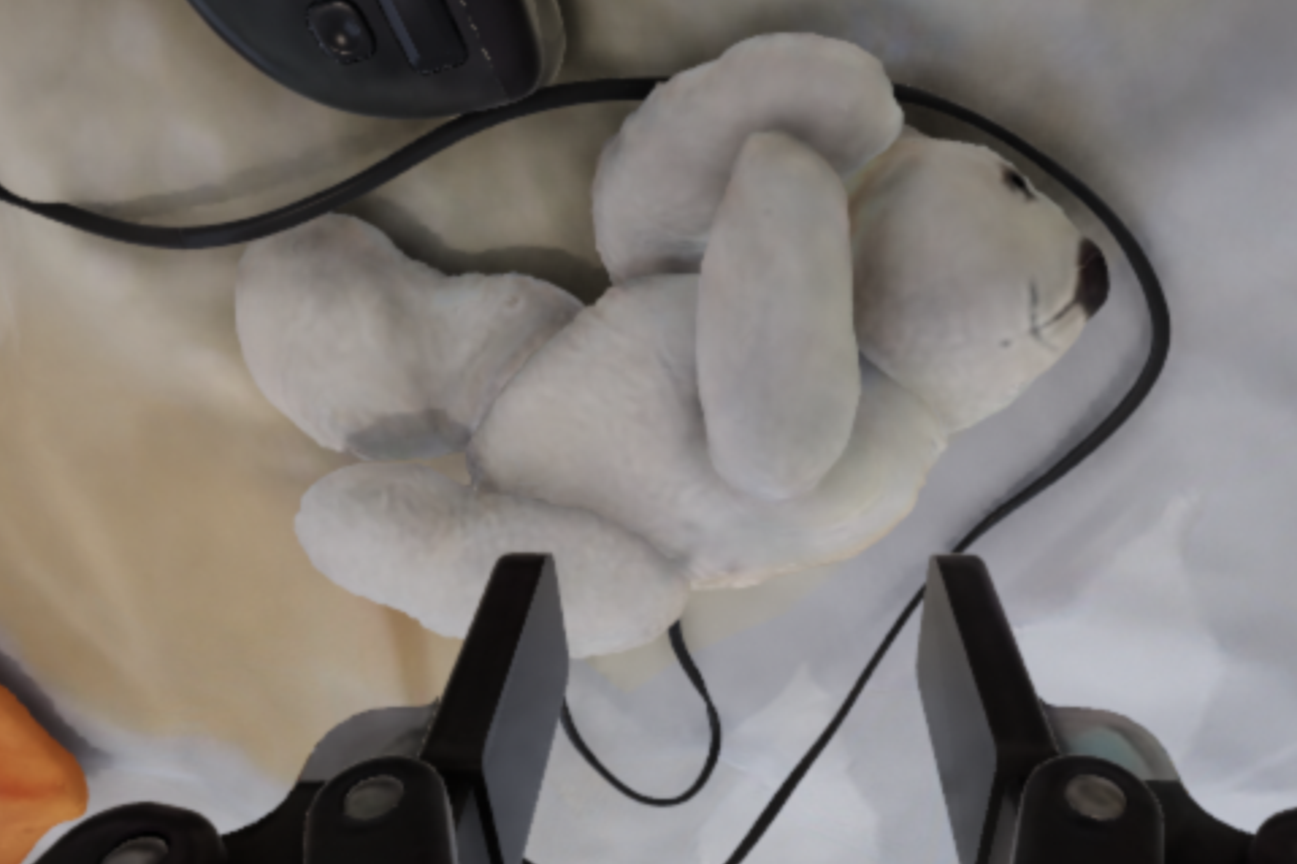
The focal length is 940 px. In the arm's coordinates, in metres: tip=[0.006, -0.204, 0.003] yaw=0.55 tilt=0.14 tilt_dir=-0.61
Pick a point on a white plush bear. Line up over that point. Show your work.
White plush bear: at (775, 280)
Spot straight below the gripper: (727, 393)
Error right in the picture ≈ 0.009 m
Error up in the picture ≈ 0.019 m
Picture right, in the arm's axes = (cos(yaw), sin(yaw)) = (cos(0.55), sin(0.55)) = (0.853, 0.523)
Picture up, in the arm's axes = (-sin(yaw), cos(yaw)) = (-0.523, 0.853)
Move = error right × picture right + error up × picture up = 0.009 × (0.853, 0.523) + 0.019 × (-0.523, 0.853) = (-0.002, 0.021) m
Goal = tip + move = (0.006, -0.204) + (-0.002, 0.021) = (0.004, -0.183) m
Distance to move = √((-0.002)² + 0.021²) = 0.021 m
Lined up before the move (within 0.02 m)? 0.021 ≥ 0.02, so no
